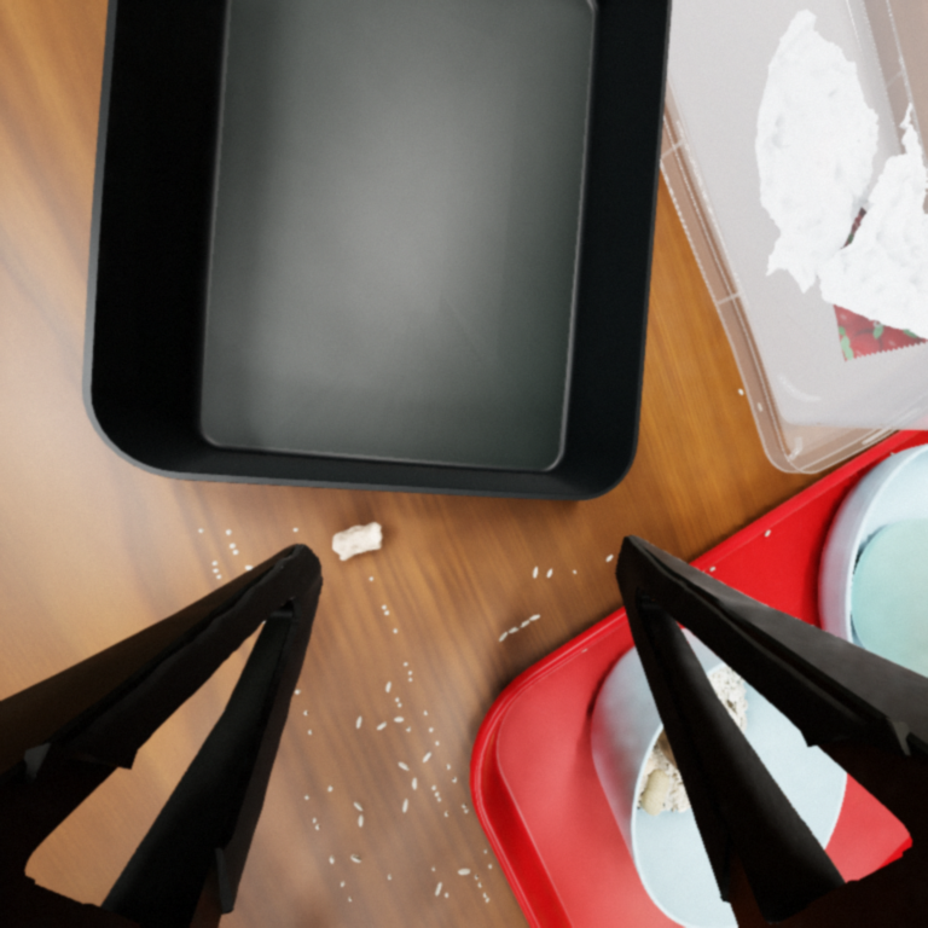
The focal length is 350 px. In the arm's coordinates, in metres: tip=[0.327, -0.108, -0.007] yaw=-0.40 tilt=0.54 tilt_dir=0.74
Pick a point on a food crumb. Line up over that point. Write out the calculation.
Food crumb: pixel (358, 534)
Spot straight below the gripper: (428, 515)
Error right in the image ≈ -0.032 m
Error up in the image ≈ -0.005 m
Image right, in the arm's axes = (cos(yaw), sin(yaw)) = (cos(-0.40), sin(-0.40)) = (0.921, -0.389)
Image up, in the arm's axes = (-sin(yaw), cos(yaw)) = (0.389, 0.921)
Move = error right × image right + error up × image up = -0.032 × (0.921, -0.389) + (-0.005) × (0.389, 0.921) = (-0.031, 0.008) m
Goal = tip + move = (0.327, -0.108) + (-0.031, 0.008) = (0.296, -0.100) m
Distance to move = √((-0.031)² + 0.008²) = 0.032 m
Lined up to begin with (within 0.02 m)? 0.032 ≥ 0.02, so no
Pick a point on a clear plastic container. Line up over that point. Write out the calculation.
Clear plastic container: pixel (696, 218)
Spot straight below the gripper: (428, 515)
Error right in the image ≈ 0.150 m
Error up in the image ≈ 0.152 m
Image right, in the arm's axes = (cos(yaw), sin(yaw)) = (cos(-0.40), sin(-0.40)) = (0.921, -0.389)
Image up, in the arm's axes = (-sin(yaw), cos(yaw)) = (0.389, 0.921)
Move = error right × image right + error up × image up = 0.150 × (0.921, -0.389) + 0.152 × (0.389, 0.921) = (0.197, 0.082) m
Goal = tip + move = (0.327, -0.108) + (0.197, 0.082) = (0.524, -0.026) m
Distance to move = √(0.197² + 0.082²) = 0.213 m
Lined up to begin with (within 0.02 m)? 0.213 ≥ 0.02, so no
